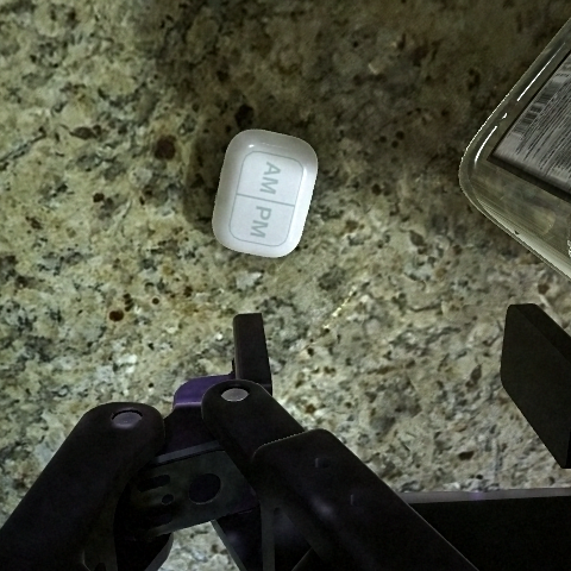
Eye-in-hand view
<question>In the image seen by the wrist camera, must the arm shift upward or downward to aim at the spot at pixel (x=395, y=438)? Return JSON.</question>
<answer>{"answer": "down"}</answer>
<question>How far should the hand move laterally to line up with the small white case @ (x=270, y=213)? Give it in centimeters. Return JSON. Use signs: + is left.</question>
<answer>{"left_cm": 1.9}</answer>
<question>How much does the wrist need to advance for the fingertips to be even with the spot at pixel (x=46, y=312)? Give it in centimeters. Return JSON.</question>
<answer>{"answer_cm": 18.2}</answer>
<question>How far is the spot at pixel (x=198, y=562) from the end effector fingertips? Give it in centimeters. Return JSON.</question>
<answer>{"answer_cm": 30.2}</answer>
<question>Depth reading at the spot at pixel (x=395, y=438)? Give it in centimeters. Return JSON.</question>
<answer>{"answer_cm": 40.0}</answer>
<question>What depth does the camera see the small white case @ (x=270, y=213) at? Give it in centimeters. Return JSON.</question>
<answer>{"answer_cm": 32.7}</answer>
